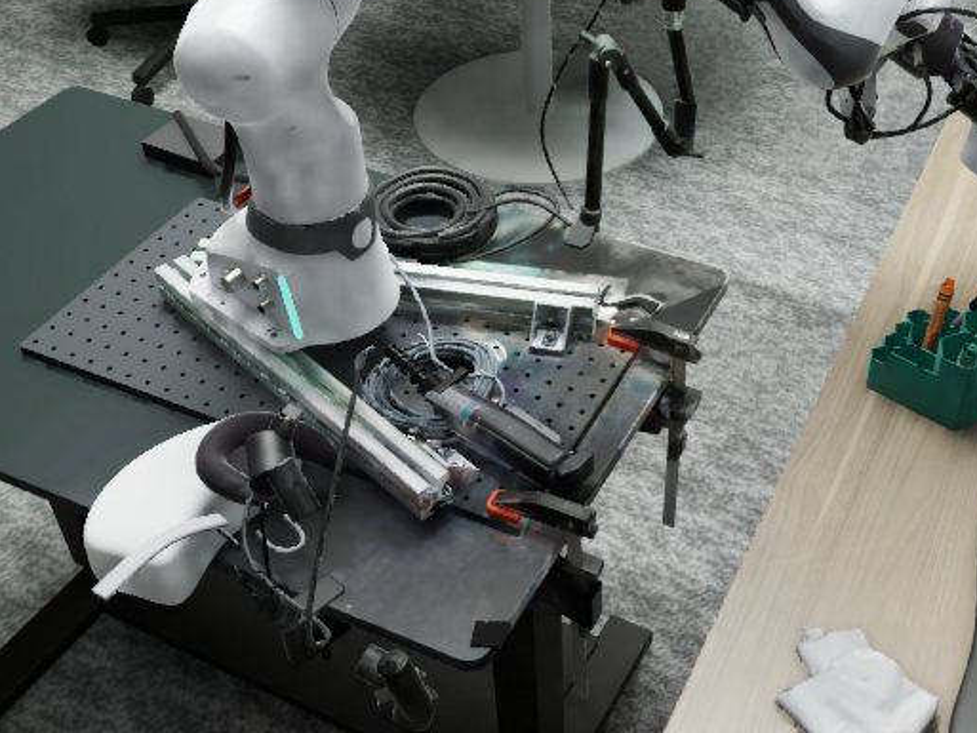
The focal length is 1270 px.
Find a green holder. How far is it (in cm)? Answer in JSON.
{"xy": [888, 376], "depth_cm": 133.5}
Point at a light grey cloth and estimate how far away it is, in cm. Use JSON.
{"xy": [867, 695], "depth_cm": 106.8}
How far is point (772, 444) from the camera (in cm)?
231.9
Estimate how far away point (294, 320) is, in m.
1.27
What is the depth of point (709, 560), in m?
2.12
